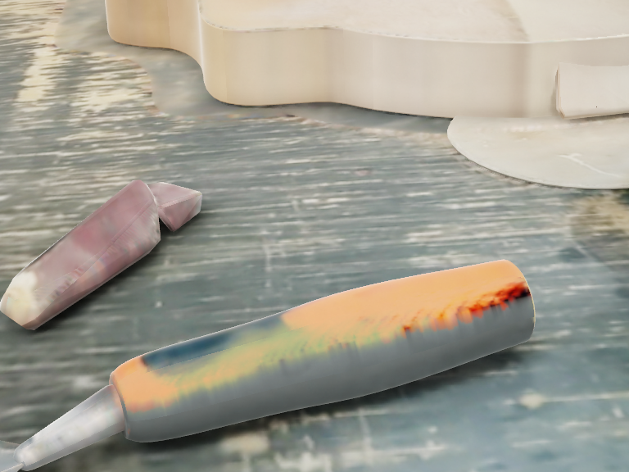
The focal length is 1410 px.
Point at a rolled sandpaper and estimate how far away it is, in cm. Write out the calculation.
Position in the image: (129, 223)
Opposite edges: (78, 224), (118, 274)
Size in the image = sqrt((118 - 78)**2 + (274 - 224)**2) = 64 px
Physical size ~ 2.4 cm
Depth = focal length * physical size / size in the image = 1410 * 2.4 / 64 = 52.9 cm
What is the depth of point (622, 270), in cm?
50.1
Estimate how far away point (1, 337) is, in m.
0.473
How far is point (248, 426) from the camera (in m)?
0.419
